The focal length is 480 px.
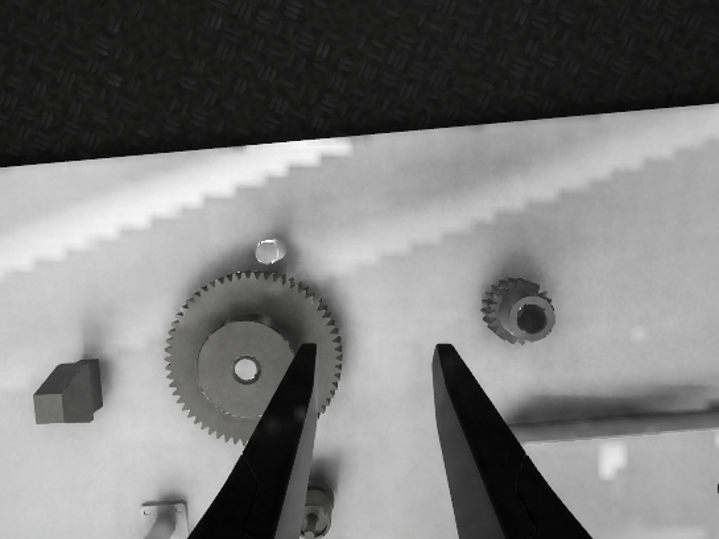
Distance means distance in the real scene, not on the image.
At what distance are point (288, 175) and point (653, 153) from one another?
131mm

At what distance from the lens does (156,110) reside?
0.577 feet

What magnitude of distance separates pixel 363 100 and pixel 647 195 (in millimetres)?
108

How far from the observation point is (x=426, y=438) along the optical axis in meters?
0.18

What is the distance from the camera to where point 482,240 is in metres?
0.17

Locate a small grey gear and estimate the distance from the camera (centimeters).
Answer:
(501, 297), 16.7 centimeters

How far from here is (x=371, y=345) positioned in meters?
0.18

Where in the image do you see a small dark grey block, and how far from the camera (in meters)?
[65, 396], 0.154 meters

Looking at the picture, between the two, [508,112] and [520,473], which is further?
[508,112]

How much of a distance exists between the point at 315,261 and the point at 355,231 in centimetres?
1.8

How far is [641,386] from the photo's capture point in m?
0.18

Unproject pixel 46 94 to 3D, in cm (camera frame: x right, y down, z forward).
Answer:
(-11.7, -6.5, 17.5)

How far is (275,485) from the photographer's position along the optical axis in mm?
90

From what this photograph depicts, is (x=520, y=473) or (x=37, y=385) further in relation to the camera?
(x=37, y=385)

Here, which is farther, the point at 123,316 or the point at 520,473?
the point at 123,316

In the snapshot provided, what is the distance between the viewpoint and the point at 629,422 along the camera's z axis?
0.18 metres

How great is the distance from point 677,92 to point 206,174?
0.574ft

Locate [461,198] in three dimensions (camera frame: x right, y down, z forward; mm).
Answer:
(37, -26, 174)

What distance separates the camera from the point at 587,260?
176mm
